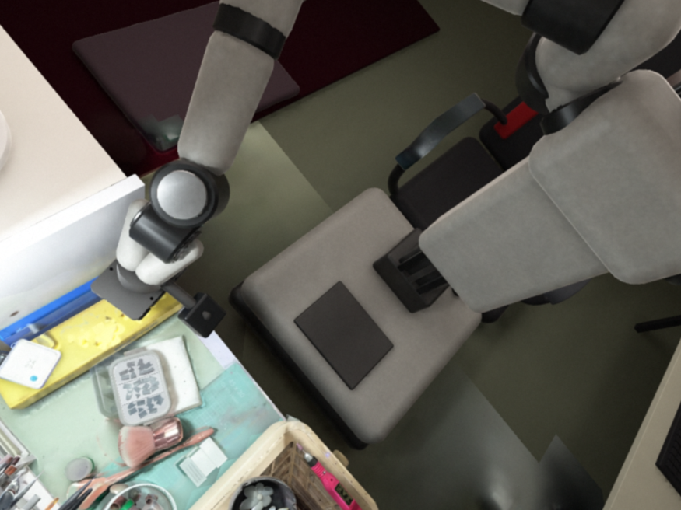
Distance between the pink electric rotary drill @ (346, 501) and the spot at pixel (294, 308) please
A rough figure will do.

They're about 18 in apart.

Order the spot at pixel (660, 498) and the pink electric rotary drill @ (346, 501) by distance to the camera: which is closest?

I'd say the pink electric rotary drill @ (346, 501).

What's the distance to the spot at pixel (294, 308) from the camera position? A rough figure will do.

40 in.

camera to the spot at pixel (498, 1) distance pls
A rough figure will do.

It's roughly 15 in from the lens.

